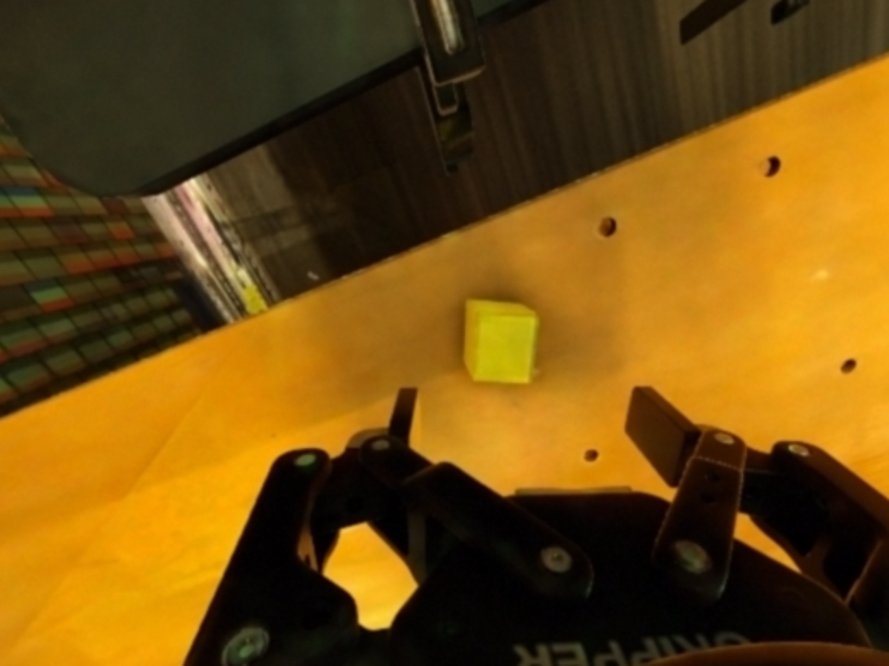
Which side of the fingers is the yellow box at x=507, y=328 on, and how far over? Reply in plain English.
About 0.3 cm to the left, I think.

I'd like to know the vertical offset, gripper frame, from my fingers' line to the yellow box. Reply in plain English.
Offset is 2.3 cm up.

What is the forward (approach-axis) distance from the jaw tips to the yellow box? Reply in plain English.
Roughly 2.0 cm ahead of the tips.

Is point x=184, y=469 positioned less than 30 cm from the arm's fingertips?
yes

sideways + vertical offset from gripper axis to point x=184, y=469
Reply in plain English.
Go 18.7 cm to the left and 6.8 cm down.

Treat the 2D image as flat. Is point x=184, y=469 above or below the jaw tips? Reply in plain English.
In the 2D image, point x=184, y=469 is below the jaw tips.

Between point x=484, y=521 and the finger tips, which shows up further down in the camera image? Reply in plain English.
Point x=484, y=521 is further down in the camera image.

